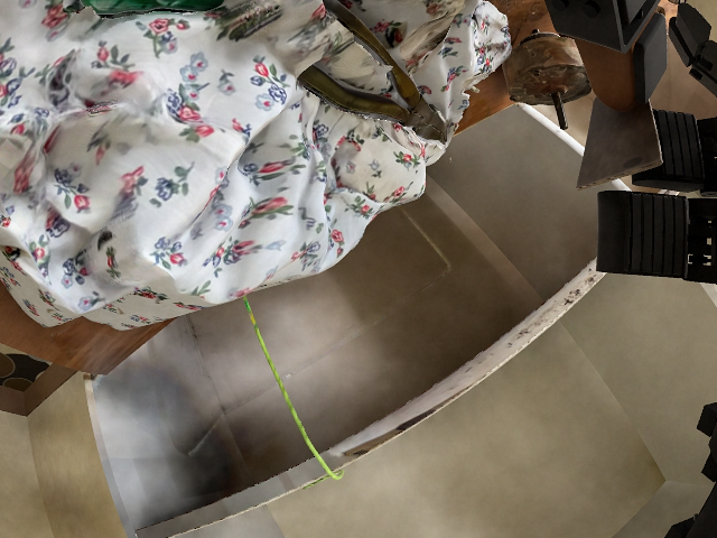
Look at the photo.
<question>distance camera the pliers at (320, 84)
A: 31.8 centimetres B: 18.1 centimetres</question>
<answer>B</answer>
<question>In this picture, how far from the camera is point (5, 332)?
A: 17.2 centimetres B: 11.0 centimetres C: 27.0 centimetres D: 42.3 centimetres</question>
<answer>A</answer>
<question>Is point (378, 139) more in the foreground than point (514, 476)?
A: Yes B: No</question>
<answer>A</answer>
